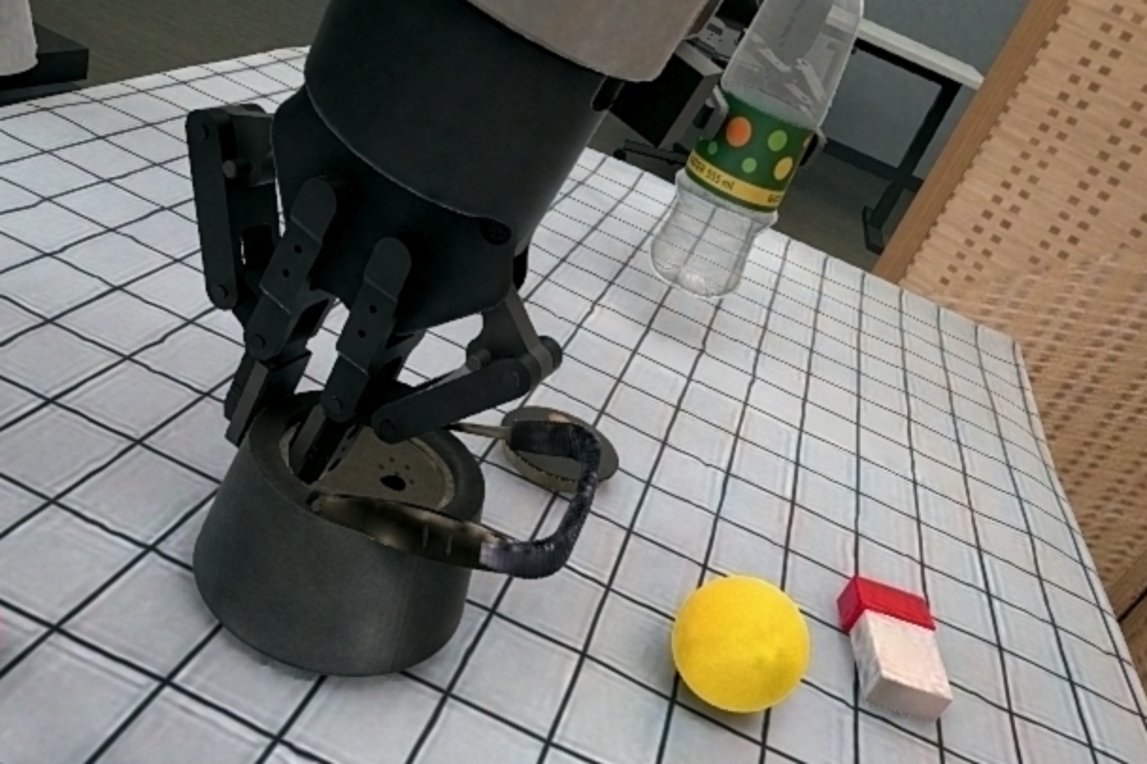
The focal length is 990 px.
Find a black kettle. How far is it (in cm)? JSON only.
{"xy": [346, 604], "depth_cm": 30.6}
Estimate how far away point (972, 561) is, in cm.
55.4
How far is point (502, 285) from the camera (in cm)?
27.5
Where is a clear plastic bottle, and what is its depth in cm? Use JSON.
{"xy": [763, 100], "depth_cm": 55.2}
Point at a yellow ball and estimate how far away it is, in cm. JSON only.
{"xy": [725, 646], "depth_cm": 35.1}
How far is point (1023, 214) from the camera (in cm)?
104.3
